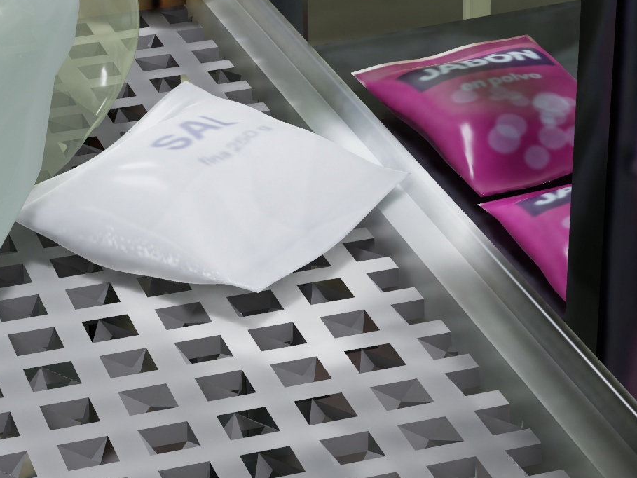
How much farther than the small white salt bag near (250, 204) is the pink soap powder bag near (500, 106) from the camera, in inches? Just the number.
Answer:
31.3
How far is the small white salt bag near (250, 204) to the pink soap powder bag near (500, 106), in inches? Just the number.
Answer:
31.9
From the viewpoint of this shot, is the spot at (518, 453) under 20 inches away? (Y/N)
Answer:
N
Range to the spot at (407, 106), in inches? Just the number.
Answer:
60.1
